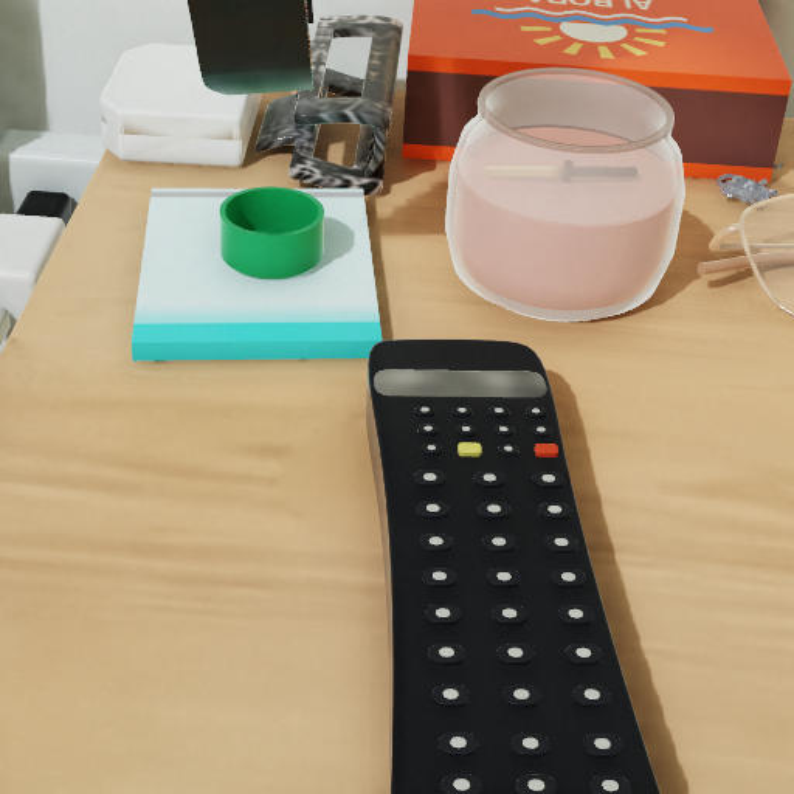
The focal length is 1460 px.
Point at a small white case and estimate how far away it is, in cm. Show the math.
Position in the image: (166, 110)
Edge pixels: (99, 100), (258, 108)
Size in the image = sqrt((258 - 99)**2 + (108 - 100)**2) = 159 px
True size ~ 5.7 cm
Depth = focal length * true size / size in the image = 1460 * 5.7 / 159 = 52.3 cm
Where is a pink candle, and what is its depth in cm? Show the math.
Position in the image: (577, 227)
Edge pixels: (448, 184), (683, 204)
Size in the image = sqrt((683 - 448)**2 + (204 - 184)**2) = 236 px
True size ~ 6.6 cm
Depth = focal length * true size / size in the image = 1460 * 6.6 / 236 = 40.8 cm
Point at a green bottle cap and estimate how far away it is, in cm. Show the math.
Position in the image: (293, 228)
Edge pixels: (220, 233), (324, 233)
Size in the image = 324 - 220 = 104 px
True size ~ 3.0 cm
Depth = focal length * true size / size in the image = 1460 * 3.0 / 104 = 42.1 cm
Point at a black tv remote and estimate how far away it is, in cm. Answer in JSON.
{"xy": [469, 700], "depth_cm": 27.8}
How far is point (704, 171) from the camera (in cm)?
50.1
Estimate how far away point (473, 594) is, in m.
0.302
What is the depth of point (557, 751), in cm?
26.9
